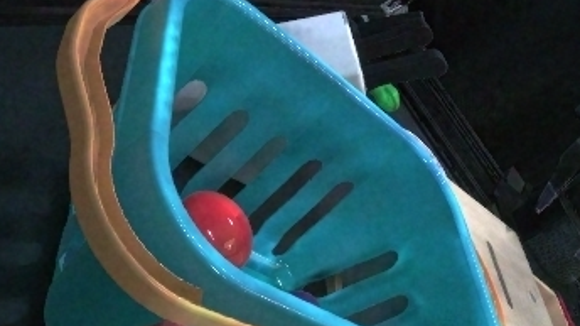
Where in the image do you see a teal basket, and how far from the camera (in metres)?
[452,320], 0.353 metres

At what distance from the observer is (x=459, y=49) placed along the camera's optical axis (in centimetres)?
101.7

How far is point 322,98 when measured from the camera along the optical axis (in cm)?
36.3

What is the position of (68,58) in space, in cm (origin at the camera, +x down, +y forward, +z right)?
(-3.6, 21.6, -7.6)

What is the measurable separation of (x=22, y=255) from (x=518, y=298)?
341 mm

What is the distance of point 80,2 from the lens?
0.412 metres

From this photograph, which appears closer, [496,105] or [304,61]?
[304,61]

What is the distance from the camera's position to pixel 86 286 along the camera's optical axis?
0.248m

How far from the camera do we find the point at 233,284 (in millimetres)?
199

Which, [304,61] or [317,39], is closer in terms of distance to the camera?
[304,61]

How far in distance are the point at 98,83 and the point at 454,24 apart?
877mm

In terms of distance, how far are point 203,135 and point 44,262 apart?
108 millimetres

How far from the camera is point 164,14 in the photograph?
0.260 meters

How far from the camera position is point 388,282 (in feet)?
1.297

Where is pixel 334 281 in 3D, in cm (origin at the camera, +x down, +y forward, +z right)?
(9.1, 47.1, 3.5)

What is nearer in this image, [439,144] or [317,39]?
[317,39]

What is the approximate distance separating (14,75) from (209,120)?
0.378 ft

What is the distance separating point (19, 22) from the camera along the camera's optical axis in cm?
38.3
